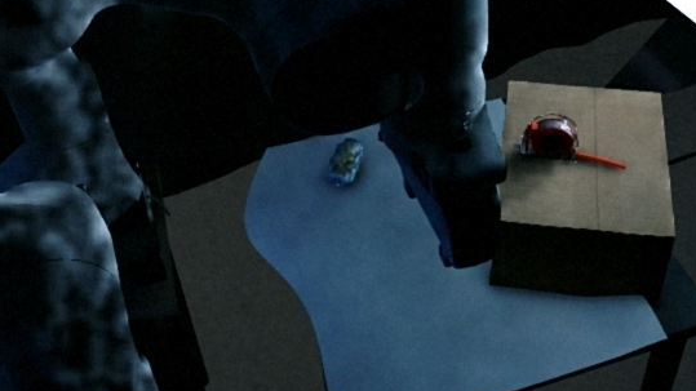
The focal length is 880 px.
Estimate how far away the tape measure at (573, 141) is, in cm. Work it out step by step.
Actual span: about 4.9 cm
Edges: (572, 162), (575, 124)
Apparent span = sqrt((575 - 572)^2 + (162 - 124)^2) = 38 px
Distance from the camera = focal length * actual span / apparent span = 880 * 4.9 / 38 = 113.5 cm
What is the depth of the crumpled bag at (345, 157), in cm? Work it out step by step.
Actual span: about 7.5 cm
Edges: (337, 185), (352, 138)
Apparent span = sqrt((352 - 337)^2 + (185 - 138)^2) = 49 px
Distance from the camera = focal length * actual span / apparent span = 880 * 7.5 / 49 = 134.7 cm
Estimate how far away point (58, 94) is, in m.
1.098
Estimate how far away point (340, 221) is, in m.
1.246
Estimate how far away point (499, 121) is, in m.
1.405
